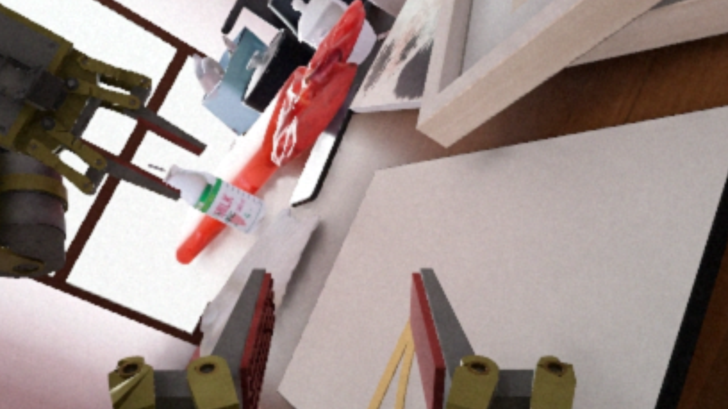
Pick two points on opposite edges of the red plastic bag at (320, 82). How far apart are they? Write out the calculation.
Physical size ≈ 24.0 cm
Edges: (279, 165), (362, 1)
Apparent size = sqrt((362 - 279)^2 + (165 - 1)^2) = 184 px
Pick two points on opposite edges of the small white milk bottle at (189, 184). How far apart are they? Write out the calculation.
Physical size ≈ 16.5 cm
Edges: (149, 164), (262, 221)
Apparent size = sqrt((262 - 149)^2 + (221 - 164)^2) = 127 px
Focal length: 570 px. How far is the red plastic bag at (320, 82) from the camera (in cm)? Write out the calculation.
Distance from the camera = focal length * physical size / apparent size = 570 * 24.0 / 184 = 74.3 cm
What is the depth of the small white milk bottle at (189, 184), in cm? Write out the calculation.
Distance from the camera = focal length * physical size / apparent size = 570 * 16.5 / 127 = 74.1 cm
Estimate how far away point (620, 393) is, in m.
0.193
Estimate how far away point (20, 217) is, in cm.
56.1
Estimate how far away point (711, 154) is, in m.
0.207
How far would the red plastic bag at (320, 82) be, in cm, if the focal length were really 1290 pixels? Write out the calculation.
Distance from the camera = focal length * physical size / apparent size = 1290 * 24.0 / 184 = 168.3 cm
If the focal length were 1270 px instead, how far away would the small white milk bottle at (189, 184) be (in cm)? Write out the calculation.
Distance from the camera = focal length * physical size / apparent size = 1270 * 16.5 / 127 = 165.0 cm
